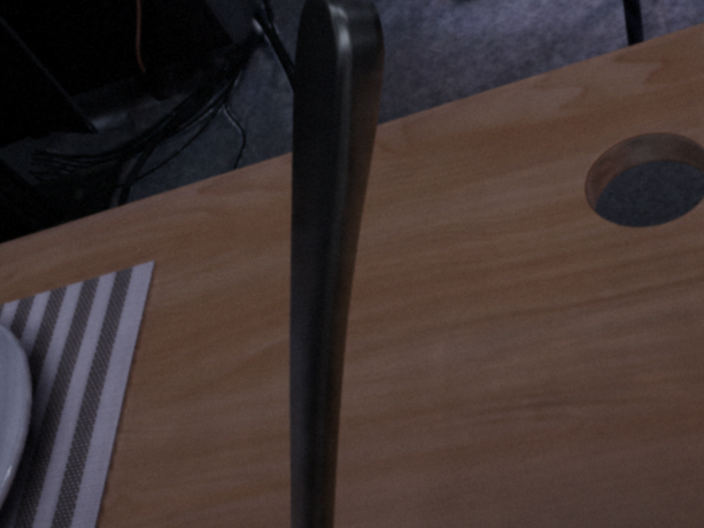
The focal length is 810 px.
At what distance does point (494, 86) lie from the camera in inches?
52.05

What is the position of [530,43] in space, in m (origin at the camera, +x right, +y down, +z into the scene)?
(0.299, -0.372, 1.348)

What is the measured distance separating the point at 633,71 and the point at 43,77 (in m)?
1.17

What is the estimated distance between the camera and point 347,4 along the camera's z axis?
0.307ft

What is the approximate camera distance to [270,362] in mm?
362

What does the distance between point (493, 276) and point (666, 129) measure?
0.10 m

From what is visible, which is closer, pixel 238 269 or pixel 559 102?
pixel 559 102

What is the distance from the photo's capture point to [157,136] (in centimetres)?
163.5

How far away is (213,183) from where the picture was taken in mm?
459

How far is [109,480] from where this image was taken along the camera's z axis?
362 millimetres

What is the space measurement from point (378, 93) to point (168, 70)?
1.72 meters

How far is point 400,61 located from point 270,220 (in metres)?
1.11

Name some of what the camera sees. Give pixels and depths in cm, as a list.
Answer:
- silver utensil (349,63): 9.3 cm

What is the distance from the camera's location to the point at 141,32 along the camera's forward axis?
5.134 ft

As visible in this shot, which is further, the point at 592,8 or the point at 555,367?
the point at 592,8

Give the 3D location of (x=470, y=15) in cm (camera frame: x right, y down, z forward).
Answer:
(21.5, -45.2, 146.1)

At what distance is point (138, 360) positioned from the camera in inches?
15.71

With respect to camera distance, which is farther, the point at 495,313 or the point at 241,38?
the point at 241,38
